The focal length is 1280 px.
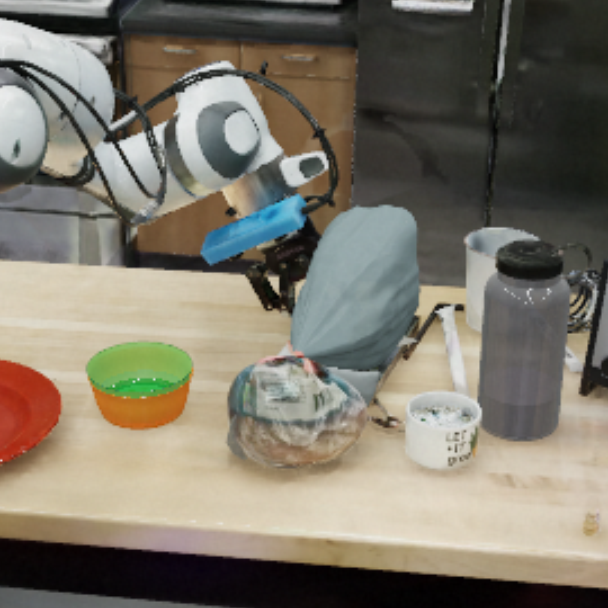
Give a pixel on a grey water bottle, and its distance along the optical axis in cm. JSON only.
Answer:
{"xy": [514, 356], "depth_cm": 136.5}

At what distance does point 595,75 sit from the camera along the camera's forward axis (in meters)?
3.337

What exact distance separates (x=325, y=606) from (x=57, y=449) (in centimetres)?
33.9

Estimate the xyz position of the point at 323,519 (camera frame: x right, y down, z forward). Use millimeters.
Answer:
(19, 216, 1277)

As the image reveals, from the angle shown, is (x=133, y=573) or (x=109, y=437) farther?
(x=109, y=437)

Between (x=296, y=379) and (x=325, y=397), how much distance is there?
0.120 ft

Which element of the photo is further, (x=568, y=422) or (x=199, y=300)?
(x=199, y=300)

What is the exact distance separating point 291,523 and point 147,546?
149 millimetres

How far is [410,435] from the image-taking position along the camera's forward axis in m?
1.356

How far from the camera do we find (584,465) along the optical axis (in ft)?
4.500

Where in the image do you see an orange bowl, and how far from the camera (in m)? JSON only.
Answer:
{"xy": [115, 406], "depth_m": 1.407}

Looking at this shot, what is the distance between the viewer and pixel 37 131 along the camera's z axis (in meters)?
1.088

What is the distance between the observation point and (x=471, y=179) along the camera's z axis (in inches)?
137.20

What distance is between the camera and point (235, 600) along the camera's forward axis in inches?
51.99

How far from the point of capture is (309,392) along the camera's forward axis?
130.3cm

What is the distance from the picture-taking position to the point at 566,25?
10.802 ft

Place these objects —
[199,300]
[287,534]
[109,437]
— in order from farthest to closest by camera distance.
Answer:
[199,300] → [109,437] → [287,534]

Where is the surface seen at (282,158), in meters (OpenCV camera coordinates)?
(-0.025, -0.172, 1.533)

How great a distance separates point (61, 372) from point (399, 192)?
2117mm
